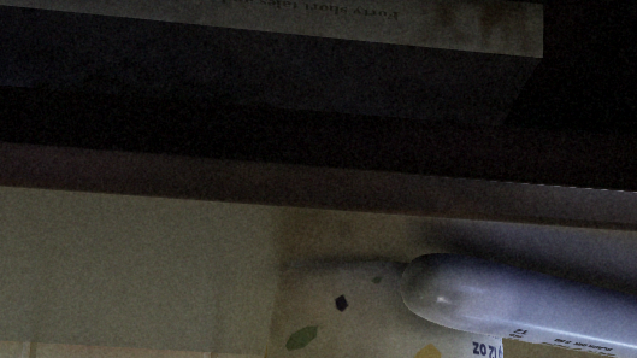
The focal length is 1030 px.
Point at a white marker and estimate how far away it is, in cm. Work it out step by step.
Pixel: (523, 298)
Endpoints: (526, 342), (541, 272)
Apparent size = √((541 − 526)² + (342 − 272)²) = 72 px
Physical size ≈ 1.8 cm
Distance = focal length × physical size / apparent size = 1030 × 1.8 / 72 = 25.8 cm
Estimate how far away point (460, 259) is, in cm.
23.6
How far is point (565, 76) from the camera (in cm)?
43.6
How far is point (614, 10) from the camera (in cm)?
37.4
